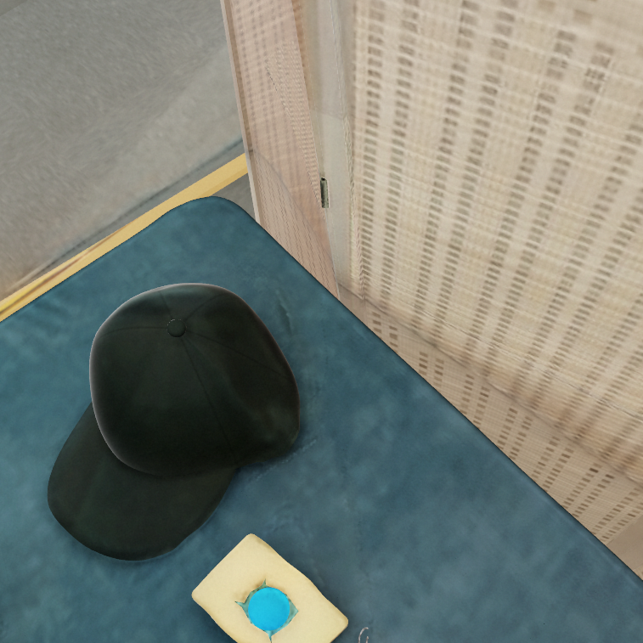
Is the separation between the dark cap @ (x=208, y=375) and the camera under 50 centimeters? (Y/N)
N.

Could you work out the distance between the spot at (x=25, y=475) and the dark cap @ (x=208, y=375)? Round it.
22 centimeters.

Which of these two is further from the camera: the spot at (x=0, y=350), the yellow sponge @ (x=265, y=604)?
The spot at (x=0, y=350).

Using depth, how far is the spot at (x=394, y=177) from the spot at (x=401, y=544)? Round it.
32 centimeters.

